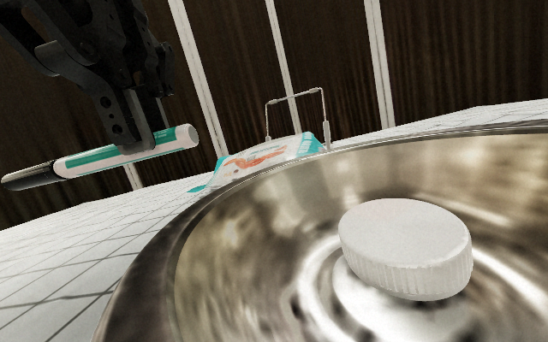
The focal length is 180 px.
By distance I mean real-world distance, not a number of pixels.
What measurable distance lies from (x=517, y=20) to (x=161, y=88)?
2.761ft

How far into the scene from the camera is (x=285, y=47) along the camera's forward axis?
1.01 meters

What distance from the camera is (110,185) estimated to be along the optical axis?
80.6 cm

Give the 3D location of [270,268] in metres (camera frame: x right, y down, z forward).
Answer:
(-0.002, 0.042, 0.076)

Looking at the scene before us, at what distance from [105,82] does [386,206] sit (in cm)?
15.9

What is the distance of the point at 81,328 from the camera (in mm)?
81

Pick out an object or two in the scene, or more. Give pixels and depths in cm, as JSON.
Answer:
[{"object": "metal wire stand", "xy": [328, 137], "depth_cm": 39.3}, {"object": "green marker", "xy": [78, 161], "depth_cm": 12.4}, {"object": "black marker cap", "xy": [41, 174], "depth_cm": 12.7}]

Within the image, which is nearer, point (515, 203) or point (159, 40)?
point (515, 203)

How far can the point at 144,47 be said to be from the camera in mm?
123

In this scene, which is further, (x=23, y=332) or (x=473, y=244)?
(x=23, y=332)

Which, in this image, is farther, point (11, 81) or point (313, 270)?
point (11, 81)

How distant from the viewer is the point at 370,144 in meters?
0.11

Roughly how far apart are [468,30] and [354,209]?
2.584ft

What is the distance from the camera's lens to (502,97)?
0.51 m

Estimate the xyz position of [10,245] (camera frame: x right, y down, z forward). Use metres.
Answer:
(-0.425, 0.121, 0.285)

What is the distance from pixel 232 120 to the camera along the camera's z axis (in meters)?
0.89

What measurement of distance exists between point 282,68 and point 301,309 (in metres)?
1.19

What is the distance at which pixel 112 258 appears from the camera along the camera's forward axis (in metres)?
0.14
